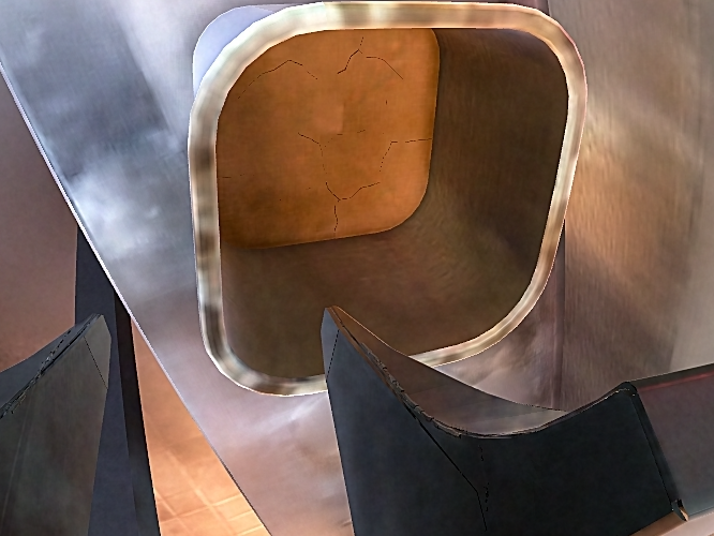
<question>distance camera the blue-purple tub seen at [499, 253]
Round it.</question>
<answer>roughly 25 cm</answer>
<question>Is the point at [13, 93] nearer the camera than the point at [608, 222], or is it the reverse?</question>
<answer>the point at [13, 93]</answer>
<question>What's the distance to the point at [80, 232] from the camera position? Round it.</question>
<answer>roughly 81 cm</answer>
<question>Would you say the point at [346, 71] or the point at [568, 288] is farther from the camera?</question>
<answer>the point at [568, 288]</answer>
